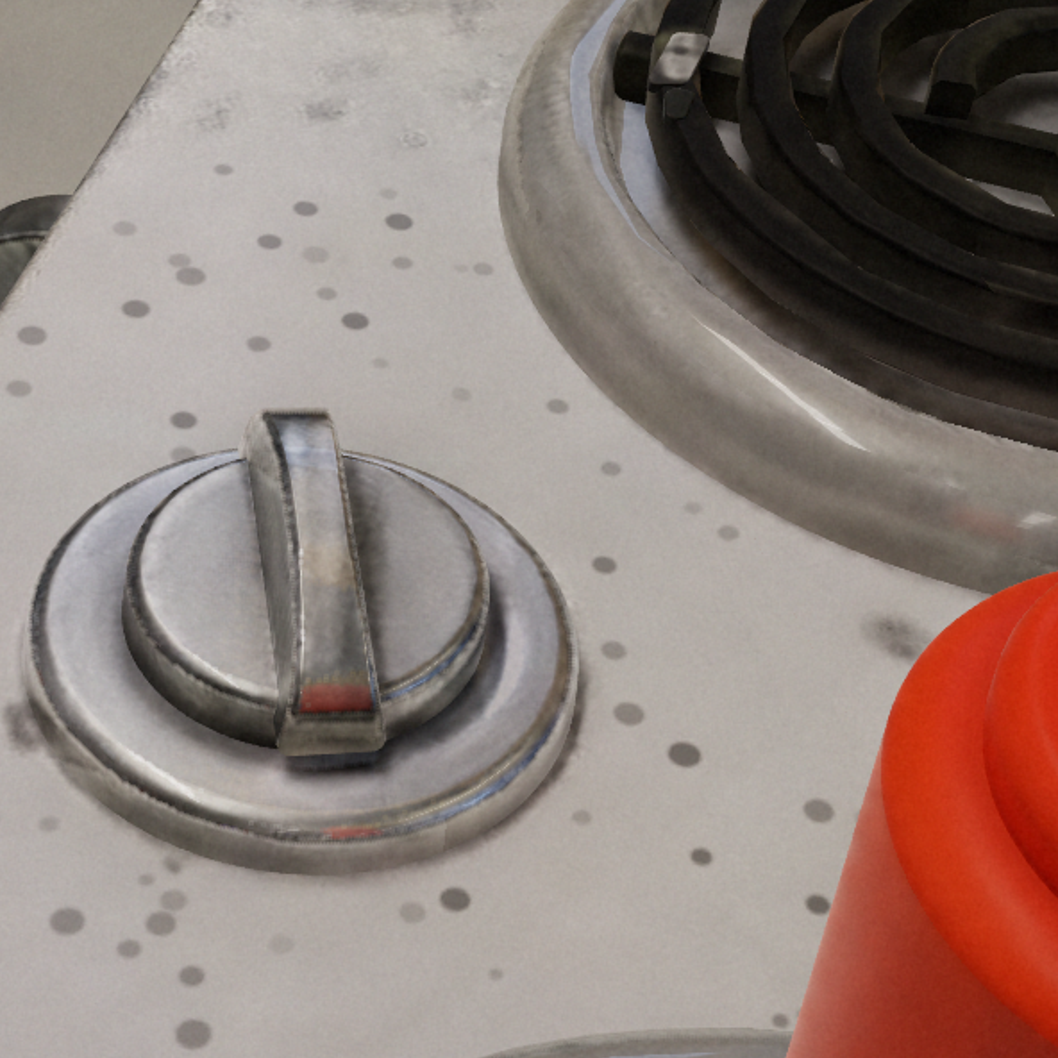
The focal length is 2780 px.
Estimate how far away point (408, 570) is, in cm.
26.6
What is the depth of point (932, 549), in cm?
29.2
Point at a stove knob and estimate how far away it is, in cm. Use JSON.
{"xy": [358, 572], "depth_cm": 25.4}
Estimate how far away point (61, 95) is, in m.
1.31
